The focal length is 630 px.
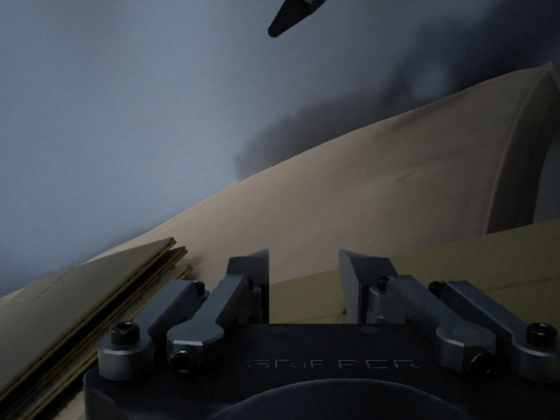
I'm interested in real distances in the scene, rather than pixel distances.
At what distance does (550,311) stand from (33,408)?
0.333 metres

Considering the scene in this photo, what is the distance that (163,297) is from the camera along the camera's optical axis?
0.460ft

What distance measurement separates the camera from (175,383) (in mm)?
115

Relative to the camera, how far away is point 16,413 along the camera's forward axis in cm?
40.7

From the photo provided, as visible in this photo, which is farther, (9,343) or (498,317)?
(9,343)

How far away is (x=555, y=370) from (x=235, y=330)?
0.209 feet

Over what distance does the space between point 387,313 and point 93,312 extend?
0.340 meters

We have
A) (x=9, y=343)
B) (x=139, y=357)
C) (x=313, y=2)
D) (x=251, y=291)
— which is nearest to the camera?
(x=139, y=357)

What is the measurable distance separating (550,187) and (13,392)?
410 millimetres

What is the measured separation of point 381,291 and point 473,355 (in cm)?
5.1

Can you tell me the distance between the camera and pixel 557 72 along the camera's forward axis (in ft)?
1.982

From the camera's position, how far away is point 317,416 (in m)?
0.082

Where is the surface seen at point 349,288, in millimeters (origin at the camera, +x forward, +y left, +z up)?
(198, -22, -24)

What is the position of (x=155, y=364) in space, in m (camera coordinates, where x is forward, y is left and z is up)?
(0.122, 0.024, -0.030)

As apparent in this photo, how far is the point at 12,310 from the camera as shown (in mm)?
610

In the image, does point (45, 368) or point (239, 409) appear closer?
point (239, 409)

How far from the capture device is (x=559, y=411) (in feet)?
0.357

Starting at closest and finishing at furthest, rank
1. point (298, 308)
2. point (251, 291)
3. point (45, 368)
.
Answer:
point (251, 291) → point (298, 308) → point (45, 368)

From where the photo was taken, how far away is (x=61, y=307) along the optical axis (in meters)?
0.504

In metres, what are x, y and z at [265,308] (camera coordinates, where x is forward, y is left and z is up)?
(0.175, 0.004, -0.027)

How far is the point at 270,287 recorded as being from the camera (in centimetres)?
36.1

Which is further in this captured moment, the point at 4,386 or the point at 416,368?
the point at 4,386
